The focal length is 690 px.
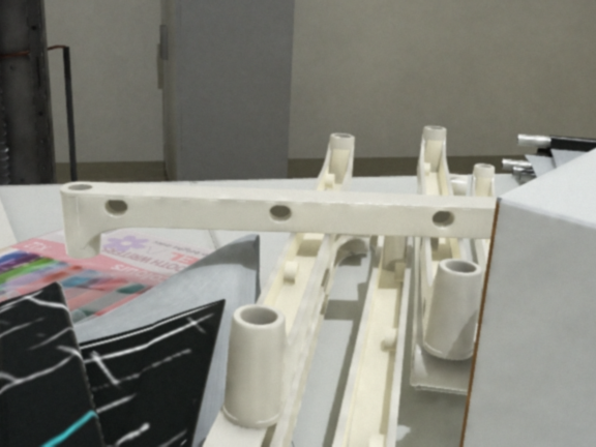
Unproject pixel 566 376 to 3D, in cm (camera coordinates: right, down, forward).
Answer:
(6.7, 3.8, 17.1)

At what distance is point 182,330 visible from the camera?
263mm

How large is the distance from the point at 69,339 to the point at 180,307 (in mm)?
60

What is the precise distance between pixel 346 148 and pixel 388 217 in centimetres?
12.9

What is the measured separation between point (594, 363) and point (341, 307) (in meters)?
0.19

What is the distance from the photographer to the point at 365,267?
0.41 metres

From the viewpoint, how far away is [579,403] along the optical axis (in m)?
0.17

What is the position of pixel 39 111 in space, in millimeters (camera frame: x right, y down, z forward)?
(-374, -163, 991)

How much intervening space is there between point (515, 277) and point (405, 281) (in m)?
0.13

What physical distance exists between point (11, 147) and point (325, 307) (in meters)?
0.84

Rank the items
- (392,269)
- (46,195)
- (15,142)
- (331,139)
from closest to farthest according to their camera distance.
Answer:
(392,269) → (331,139) → (46,195) → (15,142)

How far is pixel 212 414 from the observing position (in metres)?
0.24

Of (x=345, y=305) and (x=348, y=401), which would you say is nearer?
(x=348, y=401)

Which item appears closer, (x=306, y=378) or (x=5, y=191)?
(x=306, y=378)

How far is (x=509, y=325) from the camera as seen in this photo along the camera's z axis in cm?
18.0

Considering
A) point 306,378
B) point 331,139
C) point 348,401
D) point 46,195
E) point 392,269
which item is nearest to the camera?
point 348,401

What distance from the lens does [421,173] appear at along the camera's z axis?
41.4 cm

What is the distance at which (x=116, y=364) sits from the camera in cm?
24.2

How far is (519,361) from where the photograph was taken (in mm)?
180

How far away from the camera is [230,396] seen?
0.19 meters

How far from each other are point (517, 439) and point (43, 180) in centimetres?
95.6

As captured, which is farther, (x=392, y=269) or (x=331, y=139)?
(x=331, y=139)

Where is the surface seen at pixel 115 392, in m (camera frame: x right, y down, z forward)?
(-0.061, 0.057, 0.230)
